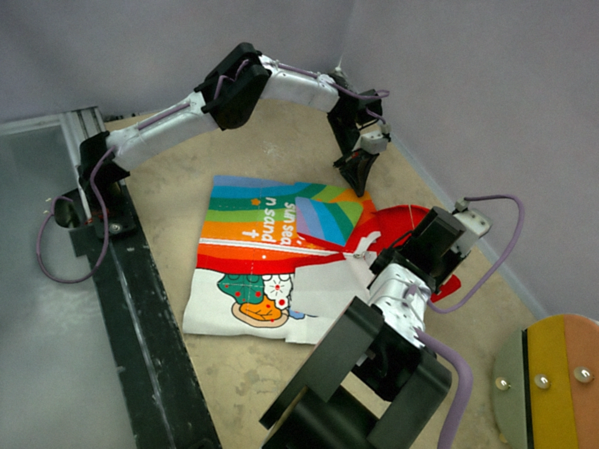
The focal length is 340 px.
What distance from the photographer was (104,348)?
1.930 feet

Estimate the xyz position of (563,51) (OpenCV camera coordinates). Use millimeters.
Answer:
(463, -304, 599)

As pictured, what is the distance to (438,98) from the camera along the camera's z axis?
855mm

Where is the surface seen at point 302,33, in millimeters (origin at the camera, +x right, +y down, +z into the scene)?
(9, -549, 979)

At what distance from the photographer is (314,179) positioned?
86.9cm

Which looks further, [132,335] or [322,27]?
[322,27]

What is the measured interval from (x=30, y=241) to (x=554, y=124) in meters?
1.03

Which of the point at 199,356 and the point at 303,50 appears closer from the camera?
the point at 199,356

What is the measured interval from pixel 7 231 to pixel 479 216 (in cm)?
86.7

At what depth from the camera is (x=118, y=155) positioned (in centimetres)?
60.4

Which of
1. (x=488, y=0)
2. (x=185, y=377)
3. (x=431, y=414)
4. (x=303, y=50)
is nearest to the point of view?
(x=431, y=414)

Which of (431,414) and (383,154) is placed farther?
(383,154)

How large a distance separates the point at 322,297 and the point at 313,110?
1.903 ft

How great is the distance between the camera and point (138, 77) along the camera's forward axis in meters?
0.85

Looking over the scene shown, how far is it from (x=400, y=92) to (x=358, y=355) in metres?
0.88

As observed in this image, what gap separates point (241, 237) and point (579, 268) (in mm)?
700

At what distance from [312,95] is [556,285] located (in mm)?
672

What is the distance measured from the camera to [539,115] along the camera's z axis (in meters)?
0.67

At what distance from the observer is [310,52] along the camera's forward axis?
41.35 inches

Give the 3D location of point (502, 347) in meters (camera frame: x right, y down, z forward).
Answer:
(0.399, 0.242, 0.673)

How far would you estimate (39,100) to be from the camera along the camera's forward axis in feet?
2.58

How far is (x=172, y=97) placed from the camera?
947 millimetres

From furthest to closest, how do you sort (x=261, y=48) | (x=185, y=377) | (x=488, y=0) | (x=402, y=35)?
(x=261, y=48)
(x=402, y=35)
(x=488, y=0)
(x=185, y=377)
